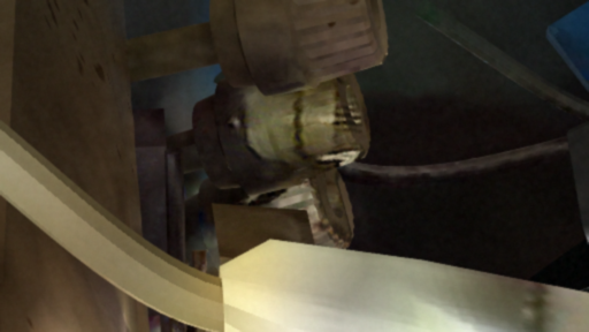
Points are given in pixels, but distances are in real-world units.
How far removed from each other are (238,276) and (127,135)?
0.497ft

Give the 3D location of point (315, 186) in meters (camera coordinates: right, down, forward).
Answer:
(0.005, 0.005, 0.476)

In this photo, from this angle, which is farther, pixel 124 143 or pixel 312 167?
pixel 312 167

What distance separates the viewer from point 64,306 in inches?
10.47

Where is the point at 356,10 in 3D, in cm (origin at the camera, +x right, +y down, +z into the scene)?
(1.4, -3.4, 43.2)

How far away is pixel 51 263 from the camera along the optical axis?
26.9cm

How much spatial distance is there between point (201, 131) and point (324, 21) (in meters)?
0.05

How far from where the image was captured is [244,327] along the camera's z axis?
0.798 feet

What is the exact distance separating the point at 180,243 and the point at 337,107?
0.171 feet

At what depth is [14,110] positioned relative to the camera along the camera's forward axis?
286mm

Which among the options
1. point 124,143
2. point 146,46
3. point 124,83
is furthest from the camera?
point 146,46

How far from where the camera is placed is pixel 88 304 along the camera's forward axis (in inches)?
10.99

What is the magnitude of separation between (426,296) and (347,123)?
0.691 ft

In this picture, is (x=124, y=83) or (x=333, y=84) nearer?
(x=124, y=83)

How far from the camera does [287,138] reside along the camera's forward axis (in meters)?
0.46

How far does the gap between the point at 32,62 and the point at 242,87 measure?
0.501 ft

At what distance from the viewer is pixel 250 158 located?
0.46m

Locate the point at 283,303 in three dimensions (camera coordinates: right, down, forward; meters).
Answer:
(-0.001, 0.017, 0.241)

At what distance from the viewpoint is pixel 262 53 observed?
0.43m

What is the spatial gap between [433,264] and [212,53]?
0.651ft

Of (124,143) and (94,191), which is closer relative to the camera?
(94,191)

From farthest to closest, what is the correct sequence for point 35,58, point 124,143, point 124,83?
1. point 124,83
2. point 124,143
3. point 35,58

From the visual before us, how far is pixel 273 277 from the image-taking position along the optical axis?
0.24 meters
